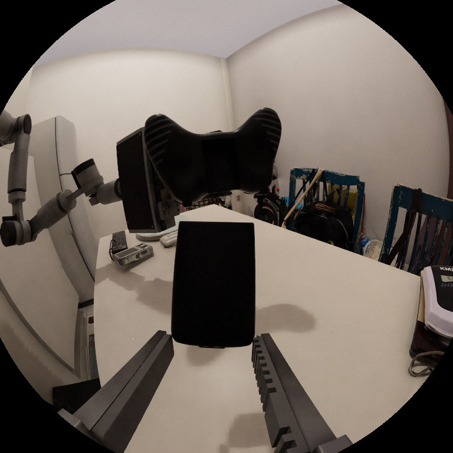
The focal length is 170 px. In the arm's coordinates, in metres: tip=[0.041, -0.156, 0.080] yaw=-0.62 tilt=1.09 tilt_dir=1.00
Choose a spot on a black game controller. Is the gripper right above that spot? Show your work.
Black game controller: at (198, 173)
Where the gripper would land: (234, 402)
Offset right in the image ≈ -0.016 m
Offset up in the image ≈ 0.142 m
Image right, in the arm's axes = (cos(yaw), sin(yaw)) = (cos(-0.62), sin(-0.62)) = (0.814, -0.581)
Image up, in the arm's axes = (-sin(yaw), cos(yaw)) = (0.581, 0.814)
Move = offset right × image right + offset up × image up = -0.016 × (0.814, -0.581) + 0.142 × (0.581, 0.814) = (0.069, 0.125) m
New position = tip + move = (0.041, -0.156) + (0.069, 0.125) = (0.110, -0.031) m
Distance to move = √(0.069² + 0.125²) = 0.143 m
Lined up (within 0.02 m)? 0.143 ≥ 0.02, so no
